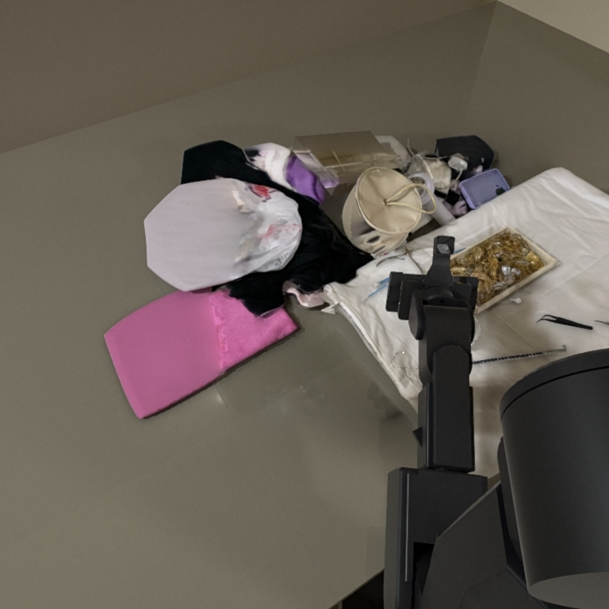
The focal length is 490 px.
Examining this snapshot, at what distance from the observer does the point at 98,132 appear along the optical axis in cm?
134.6

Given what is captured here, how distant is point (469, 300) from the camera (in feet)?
2.40

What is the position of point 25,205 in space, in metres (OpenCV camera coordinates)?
(-0.662, -0.234, 1.162)

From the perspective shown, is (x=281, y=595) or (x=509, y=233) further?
(x=509, y=233)

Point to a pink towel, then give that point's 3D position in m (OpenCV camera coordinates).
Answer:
[148,354], at (-0.281, 0.091, 0.882)

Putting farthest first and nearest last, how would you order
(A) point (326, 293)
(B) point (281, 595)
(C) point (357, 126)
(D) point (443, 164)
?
(C) point (357, 126)
(D) point (443, 164)
(A) point (326, 293)
(B) point (281, 595)

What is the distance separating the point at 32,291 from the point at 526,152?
1.22 meters

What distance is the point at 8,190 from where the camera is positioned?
3.927 ft

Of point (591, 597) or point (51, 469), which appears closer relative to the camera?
point (591, 597)

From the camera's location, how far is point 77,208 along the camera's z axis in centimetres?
115.5

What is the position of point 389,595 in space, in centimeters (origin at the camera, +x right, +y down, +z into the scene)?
(9.4, 32.1, 53.9)

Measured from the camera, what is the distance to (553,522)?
0.23 m

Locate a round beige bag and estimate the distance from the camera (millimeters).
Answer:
(370,229), 922 millimeters

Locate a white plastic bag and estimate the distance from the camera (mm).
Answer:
(266, 227), 949 mm

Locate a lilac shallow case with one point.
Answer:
(481, 182)

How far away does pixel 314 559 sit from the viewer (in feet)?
2.28

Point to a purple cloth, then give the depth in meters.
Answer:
(305, 186), 1.031 meters

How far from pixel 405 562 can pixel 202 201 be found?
769 millimetres

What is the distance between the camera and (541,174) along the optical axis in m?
1.15

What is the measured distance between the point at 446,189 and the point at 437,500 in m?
0.76

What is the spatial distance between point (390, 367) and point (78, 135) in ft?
3.52

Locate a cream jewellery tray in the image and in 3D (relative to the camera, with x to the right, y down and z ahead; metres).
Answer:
(541,254), at (0.479, -0.102, 0.987)

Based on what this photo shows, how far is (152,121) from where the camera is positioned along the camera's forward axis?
54.10 inches
